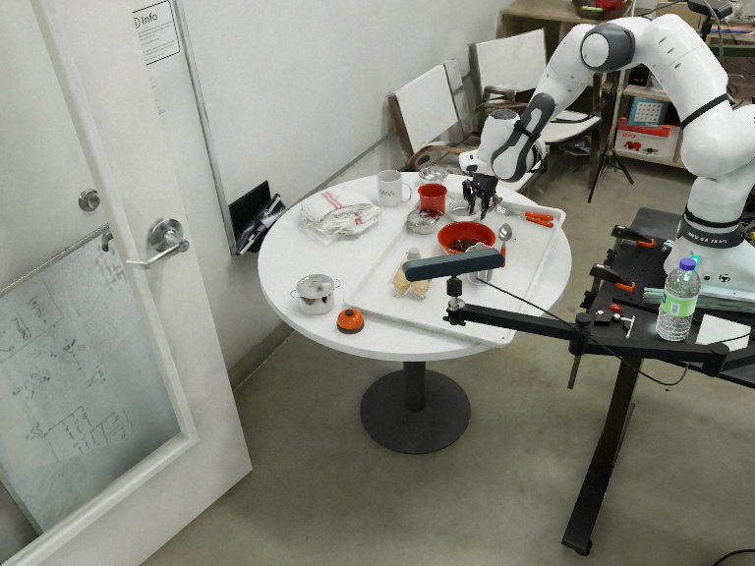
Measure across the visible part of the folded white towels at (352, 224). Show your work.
Actual span ≈ 22.2 cm
Edge pixels: (308, 235), (379, 219)
Span in the image = √((379 - 308)² + (235 - 219)²) = 73 px
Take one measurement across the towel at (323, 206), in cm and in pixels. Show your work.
Actual span ≈ 20.2 cm
Edge pixels: (300, 213), (363, 196)
Span in the image = √((363 - 300)² + (213 - 196)²) = 65 px
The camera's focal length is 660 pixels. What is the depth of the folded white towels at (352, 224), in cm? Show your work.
Distance from the camera = focal length × actual span / span in the image = 660 × 22.2 / 73 = 200.7 cm
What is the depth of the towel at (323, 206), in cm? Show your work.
Distance from the camera = focal length × actual span / span in the image = 660 × 20.2 / 65 = 205.1 cm
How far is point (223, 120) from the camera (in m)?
2.046
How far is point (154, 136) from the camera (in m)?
1.451
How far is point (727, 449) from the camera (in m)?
2.180
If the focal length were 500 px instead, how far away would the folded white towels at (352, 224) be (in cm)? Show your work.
Distance from the camera = focal length × actual span / span in the image = 500 × 22.2 / 73 = 152.1 cm
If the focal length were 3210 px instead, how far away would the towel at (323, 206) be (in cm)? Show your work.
Distance from the camera = focal length × actual span / span in the image = 3210 × 20.2 / 65 = 997.6 cm
